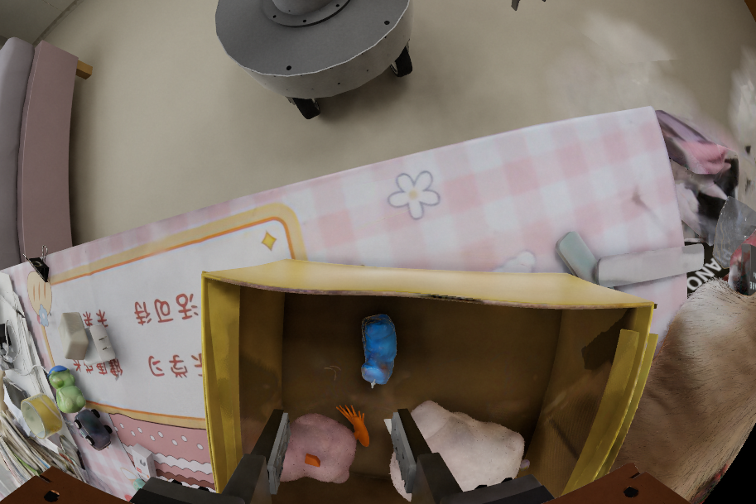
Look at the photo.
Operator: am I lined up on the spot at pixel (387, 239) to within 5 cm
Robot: no
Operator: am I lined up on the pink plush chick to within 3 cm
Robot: no
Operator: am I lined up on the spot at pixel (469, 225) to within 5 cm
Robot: no
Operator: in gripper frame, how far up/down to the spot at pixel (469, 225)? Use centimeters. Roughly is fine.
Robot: up by 9
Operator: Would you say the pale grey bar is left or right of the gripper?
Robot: right
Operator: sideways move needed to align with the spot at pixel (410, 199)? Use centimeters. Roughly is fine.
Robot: right by 5
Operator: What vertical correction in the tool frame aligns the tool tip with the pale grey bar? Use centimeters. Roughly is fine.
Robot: up by 5
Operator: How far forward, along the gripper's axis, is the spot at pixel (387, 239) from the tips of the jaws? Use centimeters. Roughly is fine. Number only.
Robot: 12
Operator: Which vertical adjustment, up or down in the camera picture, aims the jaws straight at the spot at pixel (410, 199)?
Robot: up
